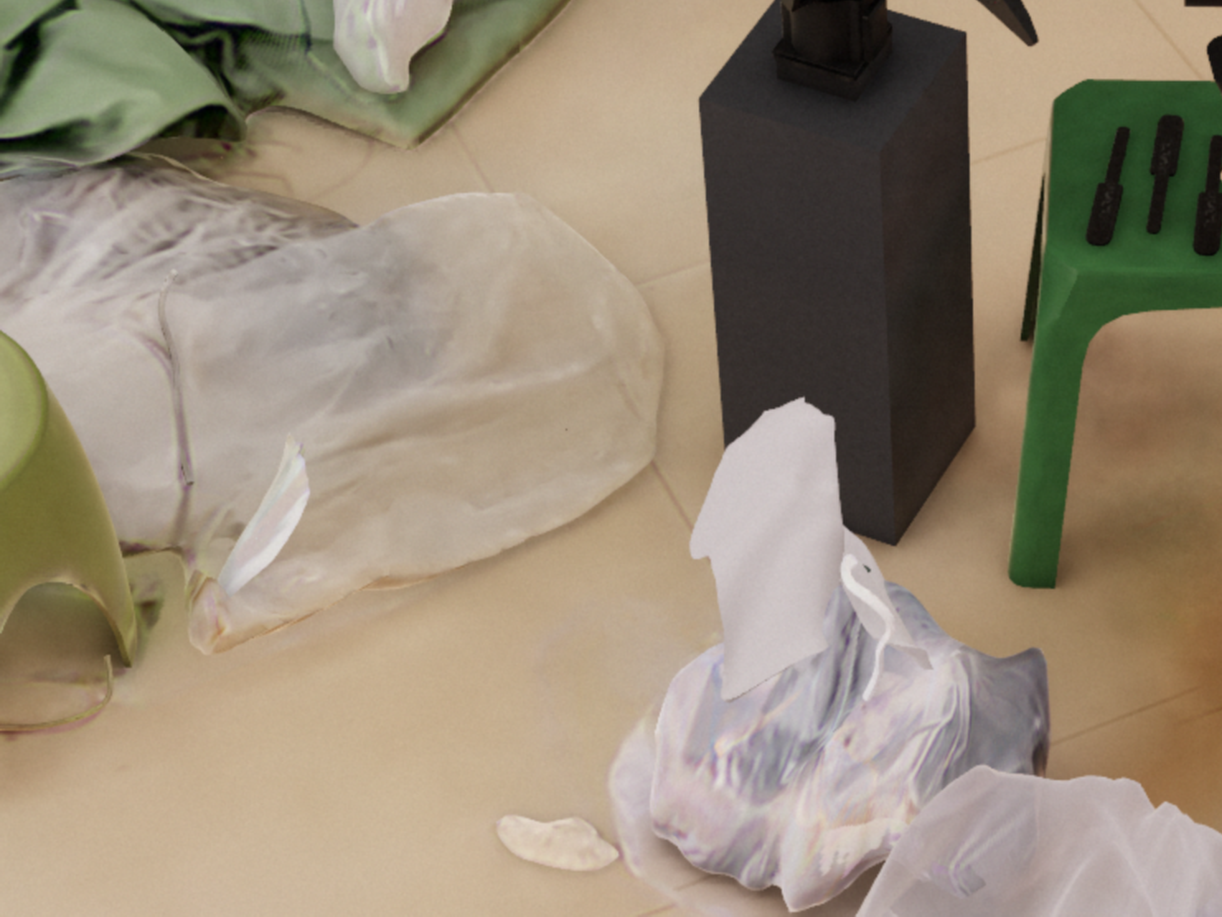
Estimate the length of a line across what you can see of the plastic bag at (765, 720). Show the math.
Physical span ≈ 24.6 cm
Endpoints: (651, 823), (909, 590)
Apparent span = √((909 − 651)² + (823 − 590)²) = 348 px
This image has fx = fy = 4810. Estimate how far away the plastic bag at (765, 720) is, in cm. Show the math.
Depth = focal length × physical span / apparent span = 4810 × 24.6 / 348 = 340.0 cm
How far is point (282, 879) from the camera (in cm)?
335.6
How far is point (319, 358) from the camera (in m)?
3.628
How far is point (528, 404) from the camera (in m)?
3.665
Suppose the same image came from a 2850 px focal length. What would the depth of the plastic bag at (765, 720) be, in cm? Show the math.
Depth = focal length × physical span / apparent span = 2850 × 24.6 / 348 = 201.5 cm
